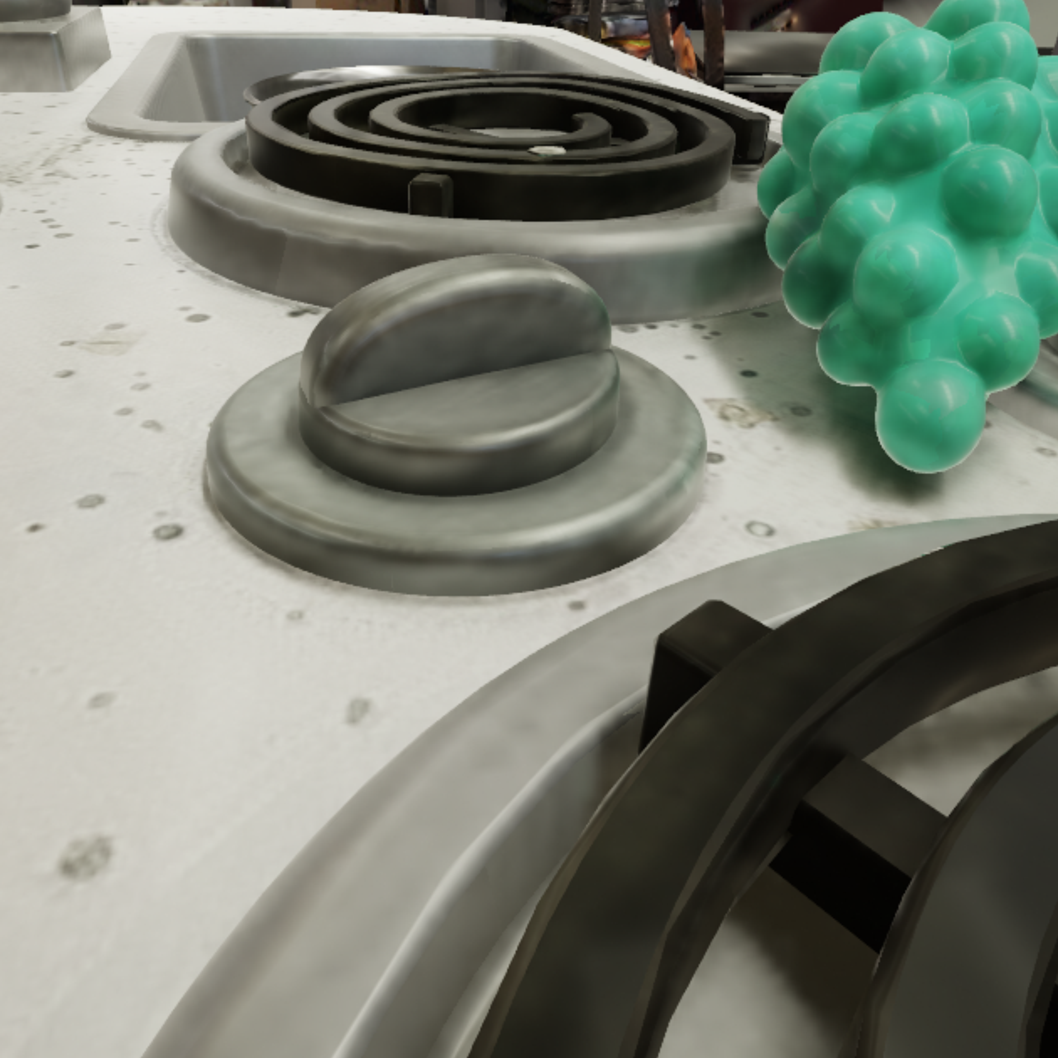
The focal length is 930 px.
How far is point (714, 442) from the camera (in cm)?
10.6
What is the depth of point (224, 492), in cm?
8.9
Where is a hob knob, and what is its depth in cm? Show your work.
Location: (467, 403)
Opposite edges: (297, 400), (614, 355)
Span in the image = √((614 − 297)² + (400 − 355)²) = 320 px
Real span ≈ 3.3 cm
Distance = focal length × real span ÷ span in the image = 930 × 3.3 ÷ 320 = 9.6 cm
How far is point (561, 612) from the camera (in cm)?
7.9
